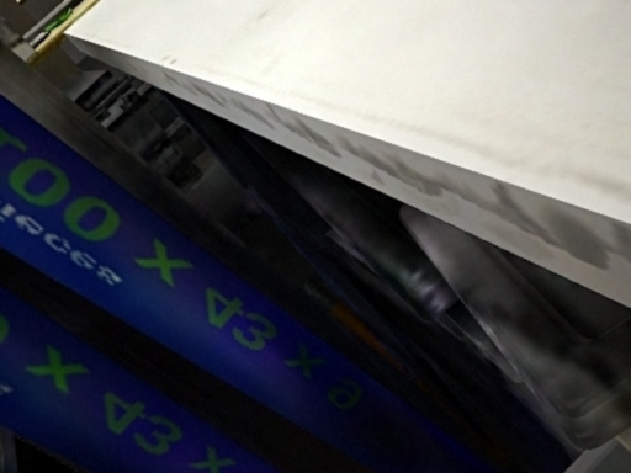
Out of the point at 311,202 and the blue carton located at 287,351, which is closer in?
The point at 311,202.
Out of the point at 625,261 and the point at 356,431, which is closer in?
The point at 625,261.
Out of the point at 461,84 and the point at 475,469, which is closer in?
The point at 461,84.
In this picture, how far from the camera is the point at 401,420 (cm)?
67.5 cm.
